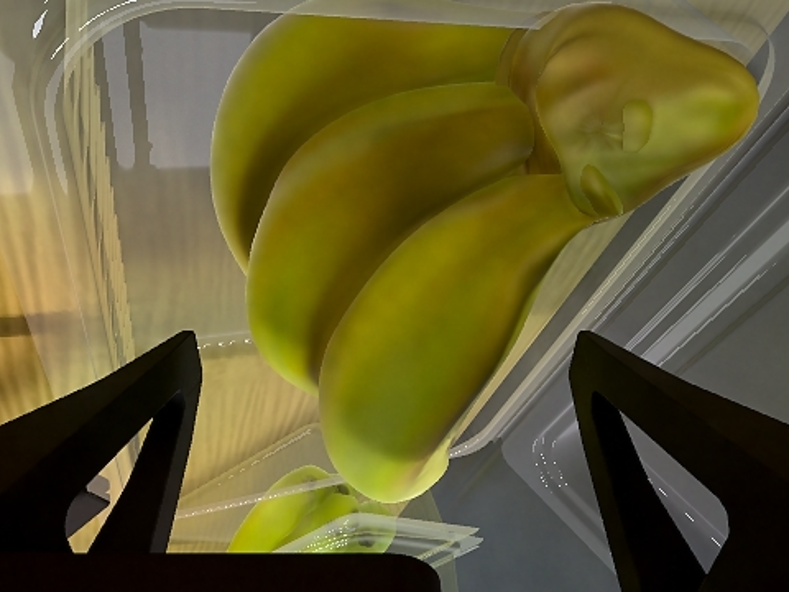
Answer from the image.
[request] lateral offset of the spot at [564, 571] from the gripper fingers?
[reply] right by 12.3 cm
[request] fingertips to the spot at [252, 46], forward component along the gripper's axis only?
[reply] 1.5 cm
[request] left shift needed to align gripper with the spot at [252, 46]?
[reply] yes
